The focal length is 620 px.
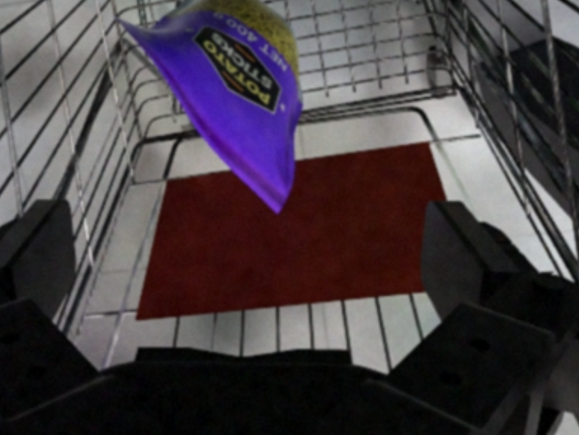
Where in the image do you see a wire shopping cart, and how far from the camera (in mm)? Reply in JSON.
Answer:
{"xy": [251, 262], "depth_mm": 548}

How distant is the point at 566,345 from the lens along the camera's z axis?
98 millimetres

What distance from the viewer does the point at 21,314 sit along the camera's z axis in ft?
0.278

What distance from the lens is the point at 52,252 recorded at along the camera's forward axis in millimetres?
132

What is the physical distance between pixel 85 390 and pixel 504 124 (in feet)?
3.587

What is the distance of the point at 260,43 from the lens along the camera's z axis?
55.5 centimetres

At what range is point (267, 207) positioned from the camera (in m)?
0.591

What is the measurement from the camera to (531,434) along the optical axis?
0.307ft

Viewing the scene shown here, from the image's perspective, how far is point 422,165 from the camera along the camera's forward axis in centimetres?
60.1

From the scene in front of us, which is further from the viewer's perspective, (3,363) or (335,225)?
(335,225)

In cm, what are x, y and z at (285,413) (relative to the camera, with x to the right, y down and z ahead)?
(-0.1, 2.4, 7.9)

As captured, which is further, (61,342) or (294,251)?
(294,251)

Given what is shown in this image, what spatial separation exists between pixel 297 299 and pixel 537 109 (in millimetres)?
532

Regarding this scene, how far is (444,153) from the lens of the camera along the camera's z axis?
629mm

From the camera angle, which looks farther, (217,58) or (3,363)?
(217,58)

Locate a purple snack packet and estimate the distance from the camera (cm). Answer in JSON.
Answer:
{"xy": [245, 71], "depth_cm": 51.9}

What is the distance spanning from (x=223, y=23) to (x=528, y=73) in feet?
2.120

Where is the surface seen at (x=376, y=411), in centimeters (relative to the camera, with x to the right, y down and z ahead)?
(0.9, 2.0, 6.7)
